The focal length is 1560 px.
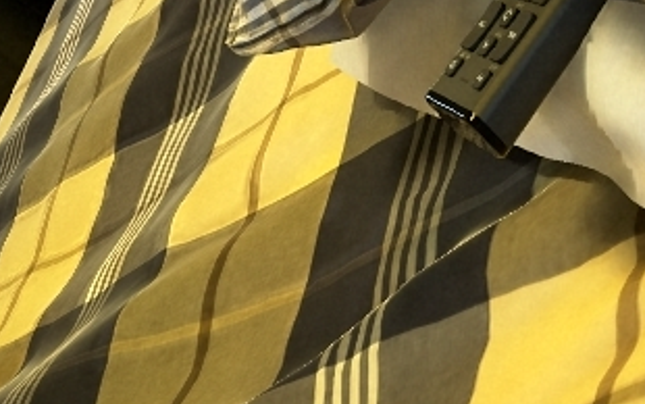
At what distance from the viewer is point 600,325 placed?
53.4cm

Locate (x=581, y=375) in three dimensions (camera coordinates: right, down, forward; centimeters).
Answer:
(8.8, 5.9, 53.0)

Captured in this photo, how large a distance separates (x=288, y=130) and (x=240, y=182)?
0.138ft

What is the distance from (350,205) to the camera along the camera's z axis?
0.76 m

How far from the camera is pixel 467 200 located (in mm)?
674

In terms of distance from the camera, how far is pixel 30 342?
3.317 feet

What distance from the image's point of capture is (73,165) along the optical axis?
3.759 ft

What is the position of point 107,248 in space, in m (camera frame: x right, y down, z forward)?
(-0.141, 0.031, 1.019)

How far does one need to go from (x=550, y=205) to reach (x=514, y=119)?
3.37 inches

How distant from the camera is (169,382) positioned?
0.80 m

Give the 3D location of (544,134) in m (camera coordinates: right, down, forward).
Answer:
(0.082, -0.025, 0.578)

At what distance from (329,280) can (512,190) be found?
0.13 m

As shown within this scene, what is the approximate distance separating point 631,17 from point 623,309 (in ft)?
0.33

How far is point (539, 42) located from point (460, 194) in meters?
0.17

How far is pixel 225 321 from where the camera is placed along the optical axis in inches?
31.33

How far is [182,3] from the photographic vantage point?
3.754ft

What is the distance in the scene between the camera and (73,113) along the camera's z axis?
1.22 metres
